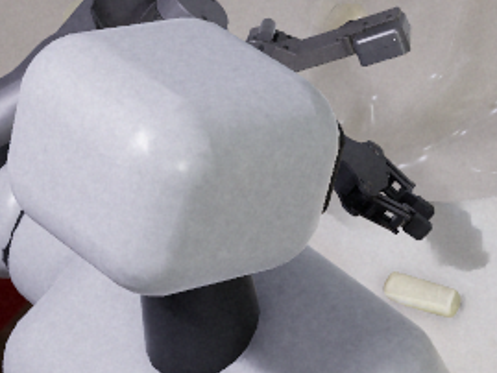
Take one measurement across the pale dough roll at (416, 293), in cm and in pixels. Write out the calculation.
Real span ~ 6.8 cm
Endpoints: (384, 283), (459, 306)
Span in pixels = sqrt((459 - 384)**2 + (306 - 283)**2) = 78 px
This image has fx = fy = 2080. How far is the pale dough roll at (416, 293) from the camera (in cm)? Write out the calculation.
Depth = focal length * real span / span in pixels = 2080 * 6.8 / 78 = 181.3 cm
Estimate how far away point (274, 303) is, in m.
1.249
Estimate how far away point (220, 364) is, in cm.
123.5
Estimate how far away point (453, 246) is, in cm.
180.1
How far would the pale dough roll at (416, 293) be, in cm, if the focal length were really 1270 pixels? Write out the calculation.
Depth = focal length * real span / span in pixels = 1270 * 6.8 / 78 = 110.7 cm
